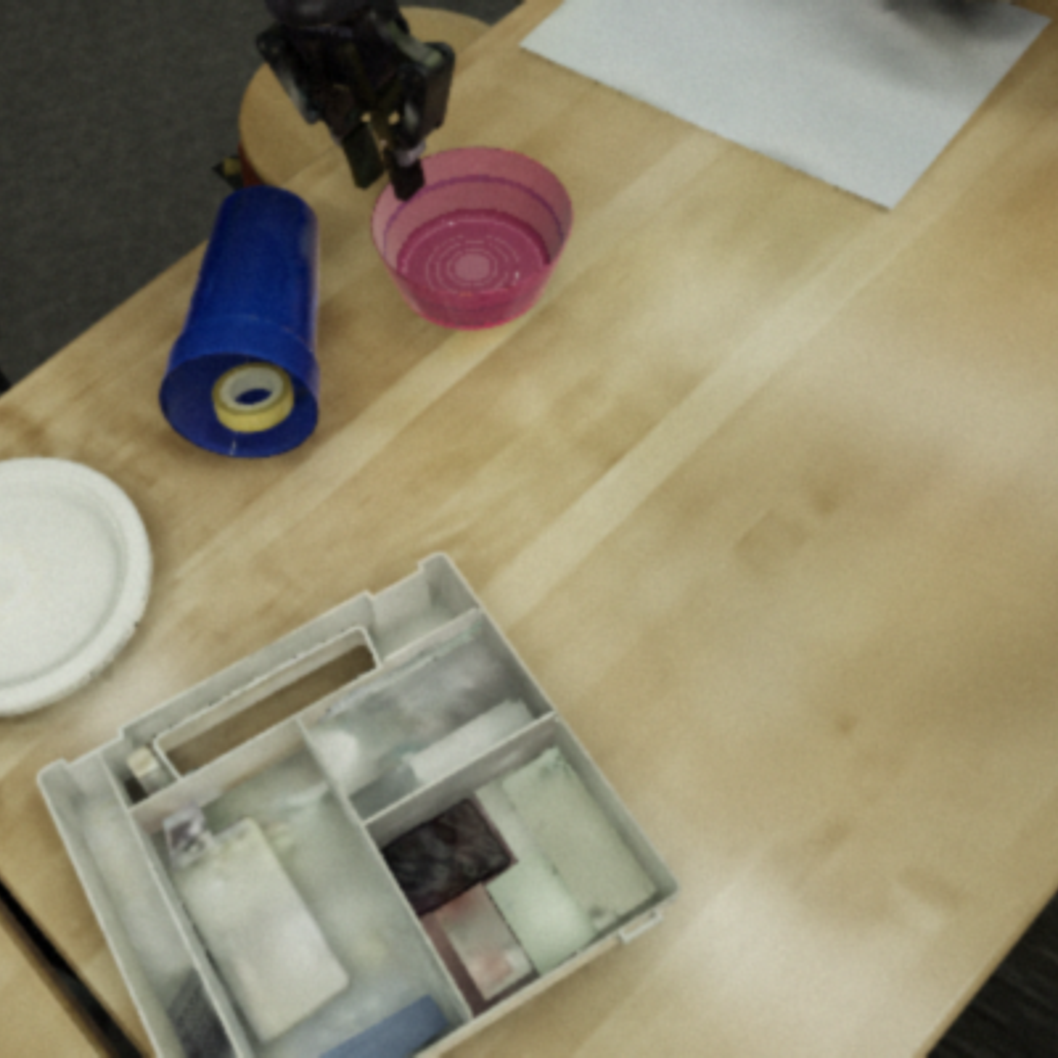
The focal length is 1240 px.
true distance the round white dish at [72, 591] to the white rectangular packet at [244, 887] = 192 millimetres
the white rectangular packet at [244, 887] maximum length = 91 millimetres
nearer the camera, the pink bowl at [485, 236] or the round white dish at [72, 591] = the round white dish
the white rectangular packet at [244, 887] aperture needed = 48 millimetres
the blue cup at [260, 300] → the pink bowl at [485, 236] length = 181 millimetres
